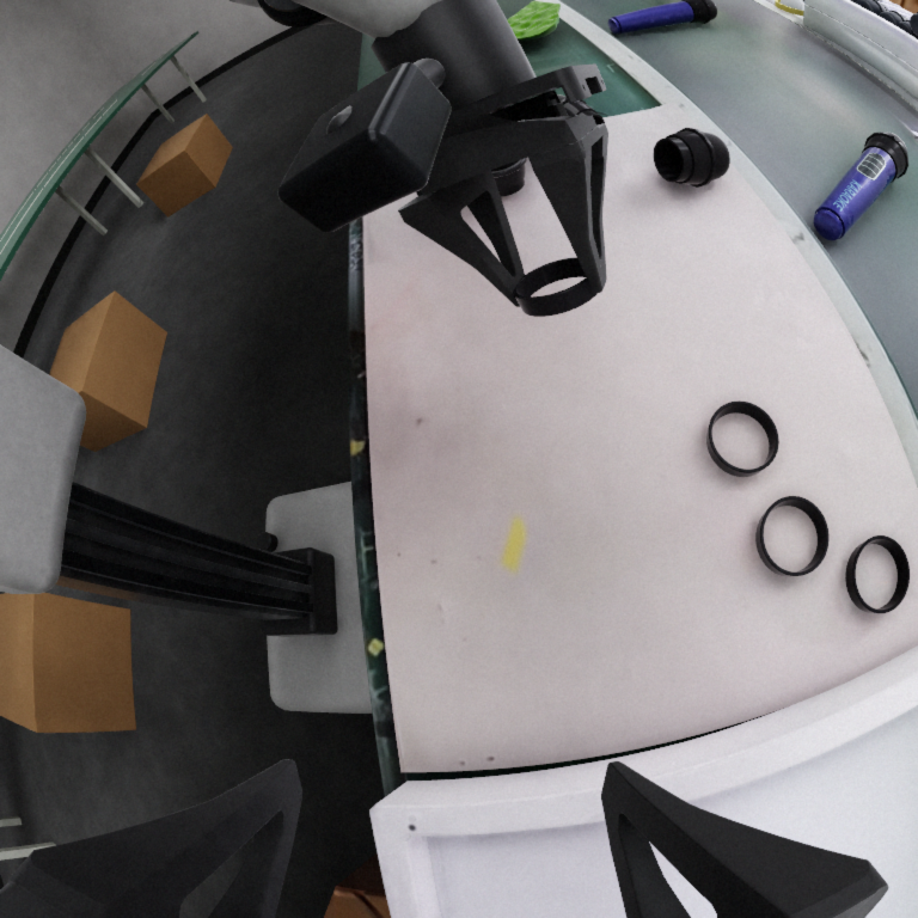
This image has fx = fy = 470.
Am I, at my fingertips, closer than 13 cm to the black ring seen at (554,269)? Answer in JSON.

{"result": false}

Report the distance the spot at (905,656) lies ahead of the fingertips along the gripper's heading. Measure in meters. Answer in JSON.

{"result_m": 0.053}

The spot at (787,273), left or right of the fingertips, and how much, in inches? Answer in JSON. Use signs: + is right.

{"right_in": 9.5}

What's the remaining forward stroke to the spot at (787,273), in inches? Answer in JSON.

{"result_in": 7.3}

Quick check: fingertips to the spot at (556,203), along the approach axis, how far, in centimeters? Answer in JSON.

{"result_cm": 8.0}

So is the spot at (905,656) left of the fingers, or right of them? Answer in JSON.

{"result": "right"}

